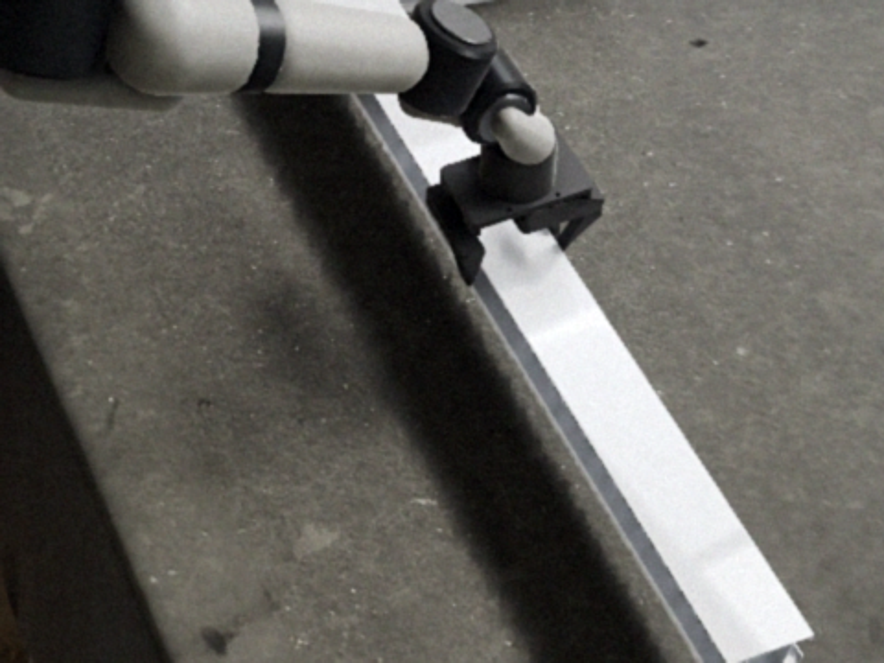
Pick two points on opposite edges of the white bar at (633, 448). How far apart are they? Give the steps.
Physical size ≈ 8.0 cm
Edges: (586, 480), (675, 421)
Apparent size = sqrt((675 - 586)^2 + (480 - 421)^2) = 107 px
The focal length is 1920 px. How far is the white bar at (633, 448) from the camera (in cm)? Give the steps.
Distance from the camera = focal length * physical size / apparent size = 1920 * 8.0 / 107 = 143.6 cm
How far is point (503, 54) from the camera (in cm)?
135.3
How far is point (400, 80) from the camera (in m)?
1.263
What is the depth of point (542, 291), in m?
1.482
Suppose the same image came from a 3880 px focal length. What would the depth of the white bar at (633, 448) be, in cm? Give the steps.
Distance from the camera = focal length * physical size / apparent size = 3880 * 8.0 / 107 = 290.1 cm
